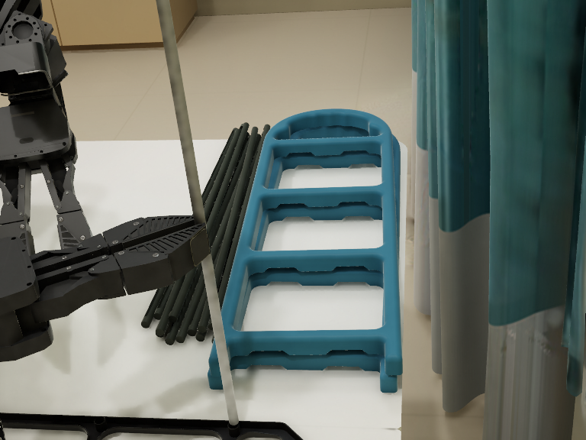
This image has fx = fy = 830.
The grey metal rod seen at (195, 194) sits 24.9 in from the camera.
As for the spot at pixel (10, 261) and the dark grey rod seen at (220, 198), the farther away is the dark grey rod seen at (220, 198).
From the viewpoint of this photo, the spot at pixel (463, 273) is 56.0 in away.
